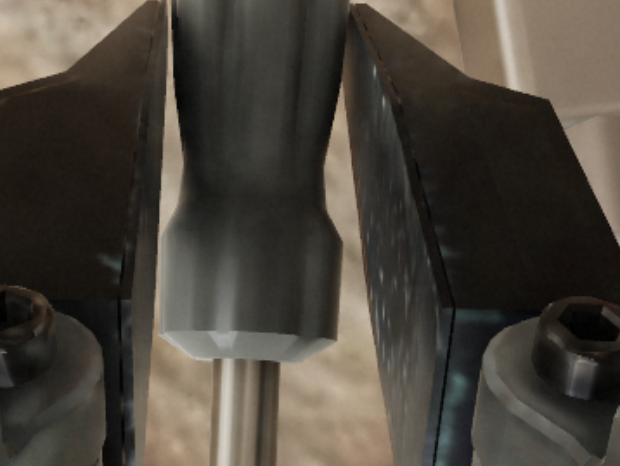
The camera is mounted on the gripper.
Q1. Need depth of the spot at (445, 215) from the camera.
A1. 0.082 meters

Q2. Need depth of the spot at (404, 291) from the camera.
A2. 0.088 meters

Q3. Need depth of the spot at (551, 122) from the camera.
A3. 0.093 meters

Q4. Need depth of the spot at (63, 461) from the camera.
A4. 0.065 meters

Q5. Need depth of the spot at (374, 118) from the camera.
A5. 0.103 meters

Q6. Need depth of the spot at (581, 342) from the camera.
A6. 0.065 meters

